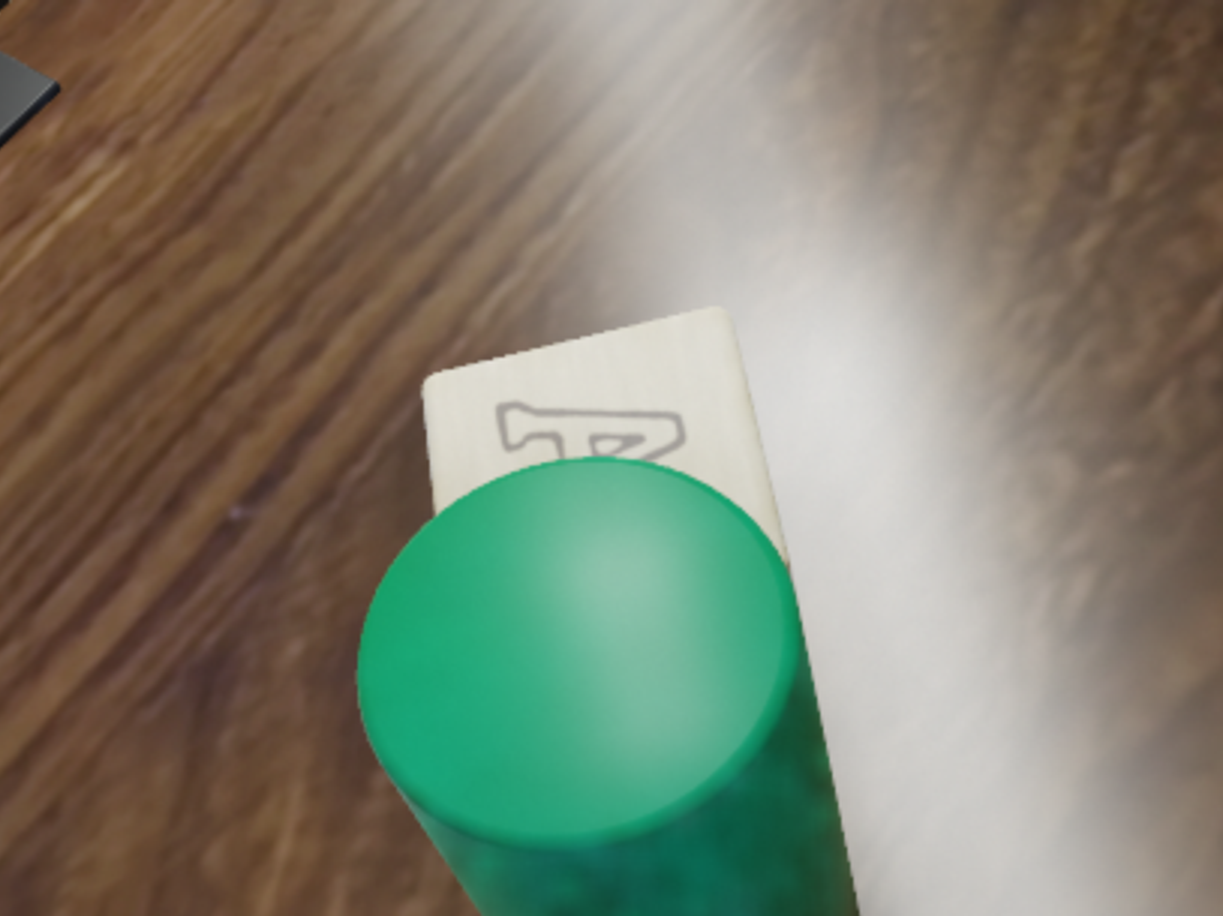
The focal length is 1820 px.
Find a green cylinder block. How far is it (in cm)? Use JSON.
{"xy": [617, 692], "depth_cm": 11.5}
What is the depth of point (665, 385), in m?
0.163
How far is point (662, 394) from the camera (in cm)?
16.2
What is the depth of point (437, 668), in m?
0.119
